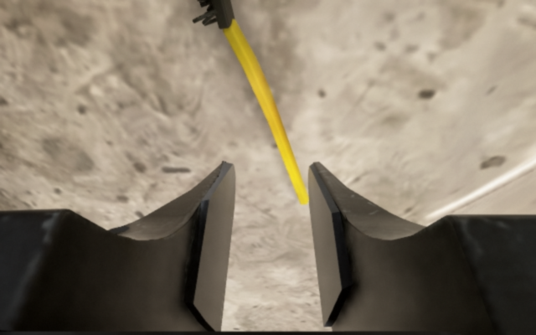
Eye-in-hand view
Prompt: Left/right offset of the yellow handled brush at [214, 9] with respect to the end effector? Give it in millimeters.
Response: 23 mm to the left

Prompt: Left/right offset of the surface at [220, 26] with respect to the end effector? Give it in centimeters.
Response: 2.1 cm to the left

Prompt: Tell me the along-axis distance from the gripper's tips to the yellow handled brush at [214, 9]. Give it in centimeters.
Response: about 5.1 cm

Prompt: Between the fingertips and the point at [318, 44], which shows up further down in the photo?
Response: the fingertips

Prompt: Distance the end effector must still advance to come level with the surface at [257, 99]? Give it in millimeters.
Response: about 47 mm

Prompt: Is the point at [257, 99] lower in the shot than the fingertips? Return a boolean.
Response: false

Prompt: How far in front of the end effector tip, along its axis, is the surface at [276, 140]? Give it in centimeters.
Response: about 4.1 cm

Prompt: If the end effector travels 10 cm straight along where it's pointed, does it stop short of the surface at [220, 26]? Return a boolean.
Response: false

